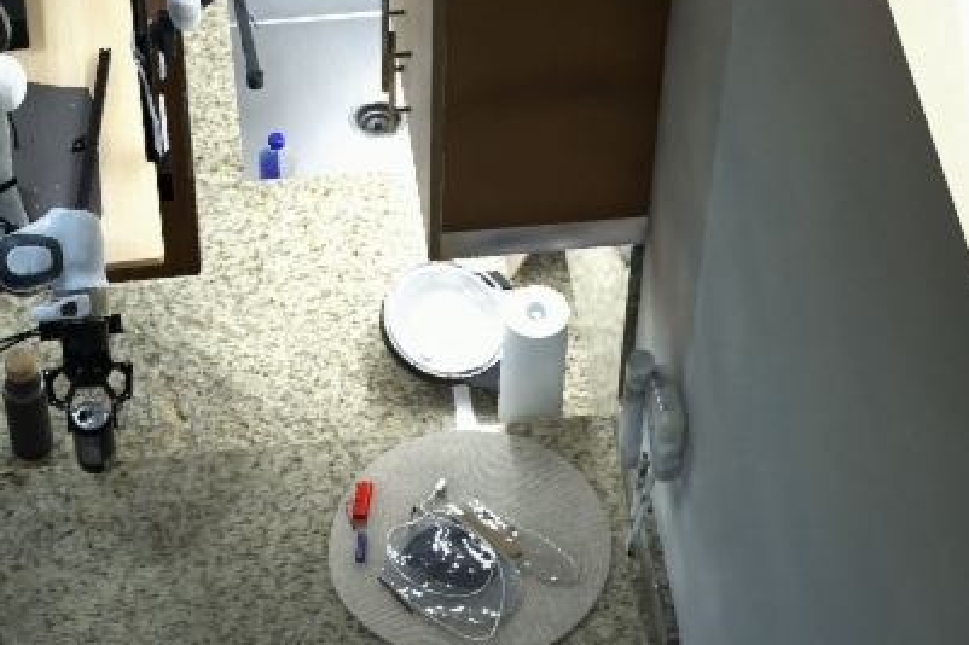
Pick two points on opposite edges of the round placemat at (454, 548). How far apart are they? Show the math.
Actual size ≈ 44.5 cm
Endpoints: (329, 548), (610, 548)
Apparent size = 610 - 329 = 281 px
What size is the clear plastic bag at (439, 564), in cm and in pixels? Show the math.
Actual size ≈ 21.4 cm
Endpoints: (398, 536), (507, 611)
Apparent size = sqrt((507 - 398)^2 + (611 - 536)^2) = 132 px
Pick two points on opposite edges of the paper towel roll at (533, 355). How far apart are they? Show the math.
Actual size ≈ 10.6 cm
Endpoints: (500, 353), (565, 357)
Apparent size = sqrt((565 - 500)^2 + (357 - 353)^2) = 65 px
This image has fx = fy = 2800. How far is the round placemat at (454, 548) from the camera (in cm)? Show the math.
Depth = focal length * actual size / apparent size = 2800 * 44.5 / 281 = 443.4 cm
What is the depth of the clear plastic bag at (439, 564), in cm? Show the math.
Depth = focal length * actual size / apparent size = 2800 * 21.4 / 132 = 453.9 cm
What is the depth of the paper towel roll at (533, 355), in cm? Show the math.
Depth = focal length * actual size / apparent size = 2800 * 10.6 / 65 = 456.6 cm
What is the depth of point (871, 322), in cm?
284.6
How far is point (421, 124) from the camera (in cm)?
412.2
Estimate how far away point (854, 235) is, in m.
2.888
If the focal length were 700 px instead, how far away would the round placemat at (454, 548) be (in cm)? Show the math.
Depth = focal length * actual size / apparent size = 700 * 44.5 / 281 = 110.9 cm
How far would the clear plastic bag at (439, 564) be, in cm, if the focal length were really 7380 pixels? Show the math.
Depth = focal length * actual size / apparent size = 7380 * 21.4 / 132 = 1196.5 cm
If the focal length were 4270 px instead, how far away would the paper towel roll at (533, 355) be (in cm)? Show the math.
Depth = focal length * actual size / apparent size = 4270 * 10.6 / 65 = 696.3 cm
